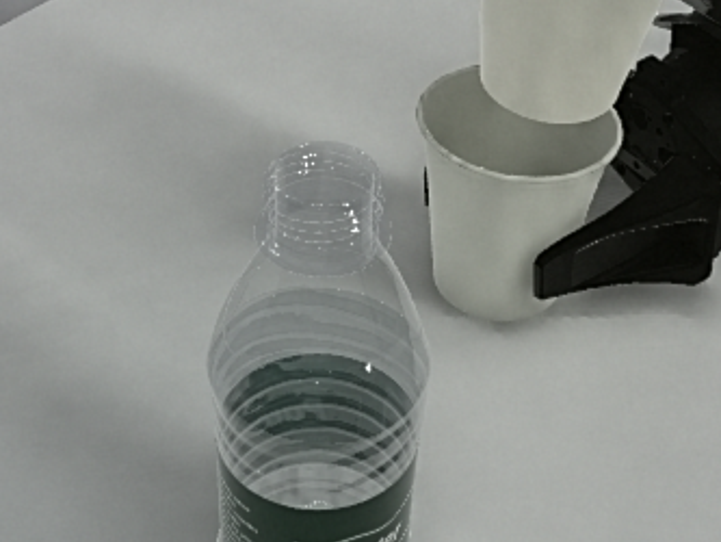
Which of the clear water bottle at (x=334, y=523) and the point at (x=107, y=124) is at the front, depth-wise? the clear water bottle at (x=334, y=523)
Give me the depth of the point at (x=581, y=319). 515 mm
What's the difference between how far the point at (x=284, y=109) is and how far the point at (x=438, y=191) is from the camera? 140 mm
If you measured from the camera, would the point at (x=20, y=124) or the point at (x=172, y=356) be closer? the point at (x=172, y=356)
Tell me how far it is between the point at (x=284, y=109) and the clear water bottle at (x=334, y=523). 307 mm
